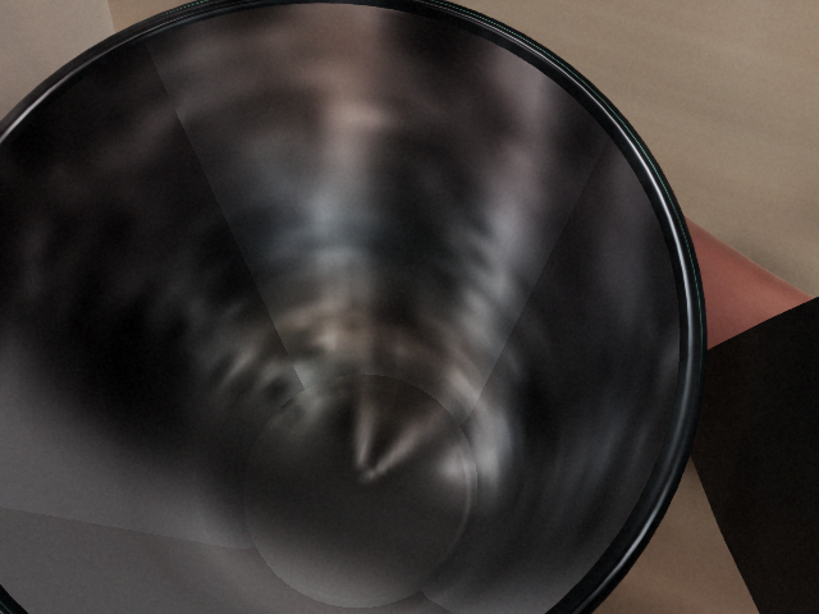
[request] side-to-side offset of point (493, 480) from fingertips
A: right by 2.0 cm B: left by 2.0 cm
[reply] A
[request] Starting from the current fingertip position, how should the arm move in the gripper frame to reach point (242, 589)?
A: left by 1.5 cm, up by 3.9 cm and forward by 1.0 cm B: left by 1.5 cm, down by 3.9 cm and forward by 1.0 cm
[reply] B
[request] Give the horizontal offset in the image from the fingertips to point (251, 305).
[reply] Left by 1.5 cm.
